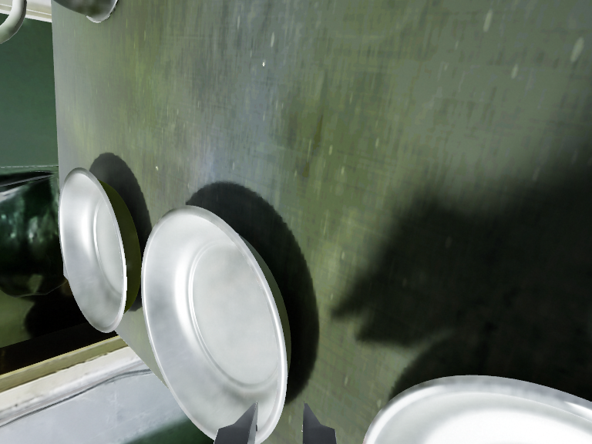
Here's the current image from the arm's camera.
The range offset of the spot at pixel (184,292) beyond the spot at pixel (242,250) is 4 inches.
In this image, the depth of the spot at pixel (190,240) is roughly 12 inches.
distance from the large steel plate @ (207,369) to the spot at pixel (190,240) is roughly 4 inches
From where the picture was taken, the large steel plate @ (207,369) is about 13 inches away.
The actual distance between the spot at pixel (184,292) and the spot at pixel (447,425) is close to 9 inches.
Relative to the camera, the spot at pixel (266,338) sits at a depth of 11 inches.
